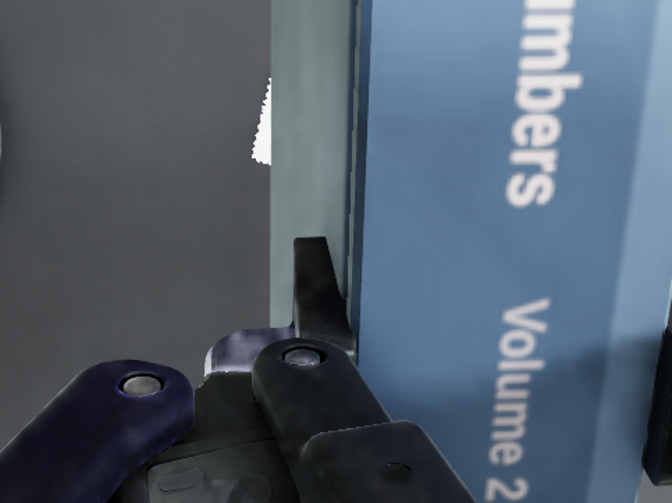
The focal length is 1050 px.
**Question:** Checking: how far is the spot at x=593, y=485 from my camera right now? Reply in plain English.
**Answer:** In camera coordinates, the spot at x=593, y=485 has a depth of 145 millimeters.

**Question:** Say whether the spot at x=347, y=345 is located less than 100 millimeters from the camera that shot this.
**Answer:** no

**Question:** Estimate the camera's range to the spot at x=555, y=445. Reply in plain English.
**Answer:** The spot at x=555, y=445 lies at roughly 142 millimeters from the camera.

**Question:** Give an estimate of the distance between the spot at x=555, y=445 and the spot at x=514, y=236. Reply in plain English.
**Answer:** The Euclidean distance from the spot at x=555, y=445 to the spot at x=514, y=236 measures 31 millimeters.

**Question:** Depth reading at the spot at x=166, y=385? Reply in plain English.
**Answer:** The camera's distance to the spot at x=166, y=385 comes out to 115 millimeters.

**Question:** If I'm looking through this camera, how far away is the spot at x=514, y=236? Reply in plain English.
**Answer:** The spot at x=514, y=236 appears at a camera distance of 129 millimeters.

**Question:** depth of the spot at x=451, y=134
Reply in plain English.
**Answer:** Seen from the camera, the spot at x=451, y=134 lies at a depth of 123 millimeters.

